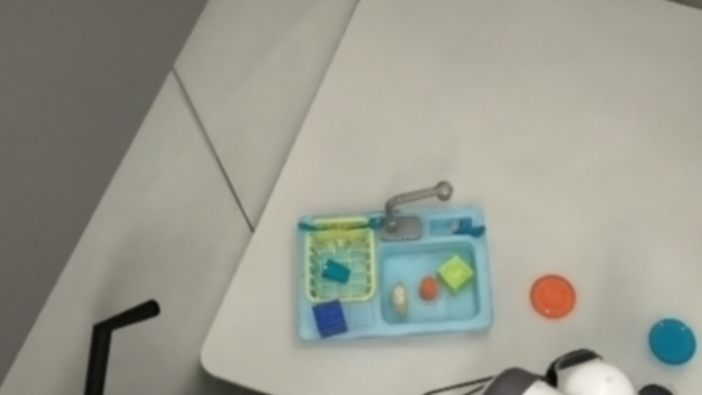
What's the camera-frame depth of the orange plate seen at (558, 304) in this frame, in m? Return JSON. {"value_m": 1.87}
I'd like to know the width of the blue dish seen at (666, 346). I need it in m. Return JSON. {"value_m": 0.10}
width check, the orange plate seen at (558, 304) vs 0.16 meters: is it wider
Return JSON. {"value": false}
